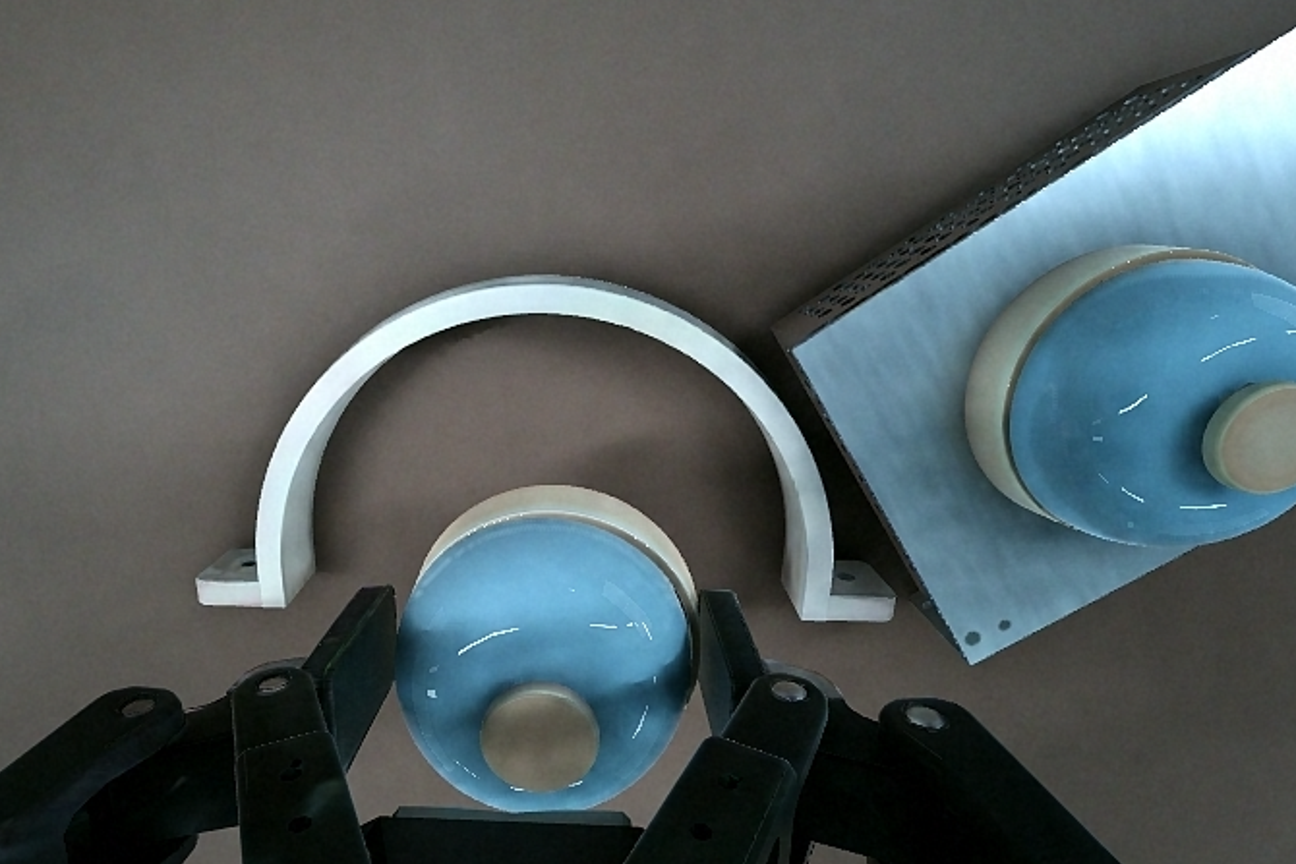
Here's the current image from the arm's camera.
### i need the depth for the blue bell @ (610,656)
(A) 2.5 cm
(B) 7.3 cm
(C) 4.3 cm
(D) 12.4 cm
(D) 12.4 cm

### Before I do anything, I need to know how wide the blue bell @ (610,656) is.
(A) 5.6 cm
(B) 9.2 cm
(A) 5.6 cm

